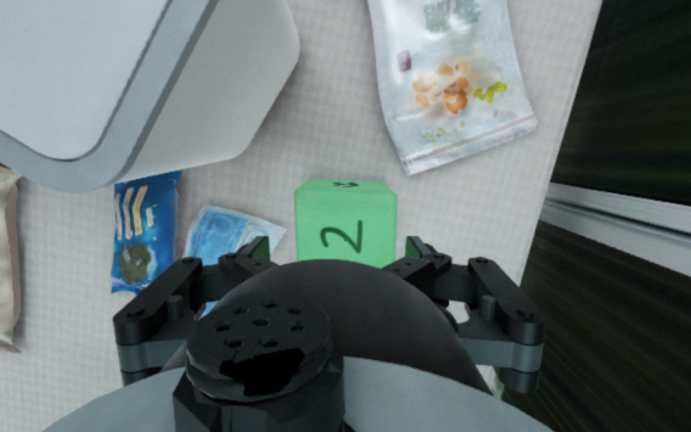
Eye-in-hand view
In camera coordinates, point <72, 101> has a depth of 0.118m.
The vector from point <256, 270> to point <197, 31> has a length of 0.090m.
From the viewpoint of this photo, point <256, 270> is 0.124m away.
Straight-line distance, point <72, 101> to point <117, 116>: 0.017m.
Of point <117, 116> and point <263, 391>, the one with the larger depth is point <117, 116>.
The distance from the camera to point <197, 31> comes out to 0.114m.
As the crow flies, point <263, 391> to point <136, 134> is 0.134m.
